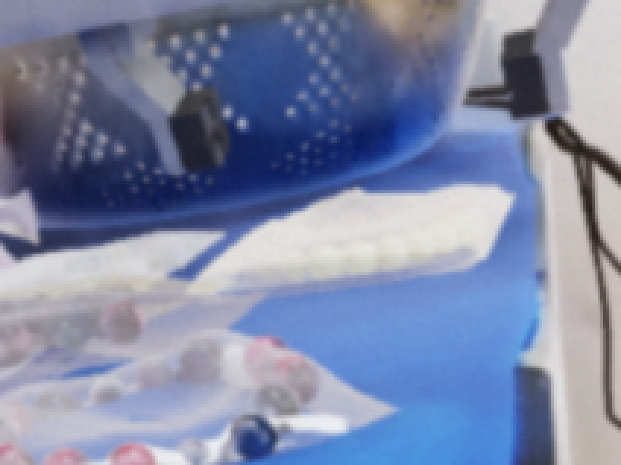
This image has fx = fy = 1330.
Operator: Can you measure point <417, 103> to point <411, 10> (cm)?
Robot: 3.7 cm
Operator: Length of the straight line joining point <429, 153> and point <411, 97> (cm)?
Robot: 7.0 cm
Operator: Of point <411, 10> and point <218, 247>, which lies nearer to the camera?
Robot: point <218, 247>
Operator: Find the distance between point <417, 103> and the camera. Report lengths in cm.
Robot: 49.5 cm
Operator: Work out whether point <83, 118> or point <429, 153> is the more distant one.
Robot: point <429, 153>
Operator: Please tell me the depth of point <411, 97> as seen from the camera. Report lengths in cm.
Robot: 49.0 cm
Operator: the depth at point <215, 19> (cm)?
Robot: 44.1 cm
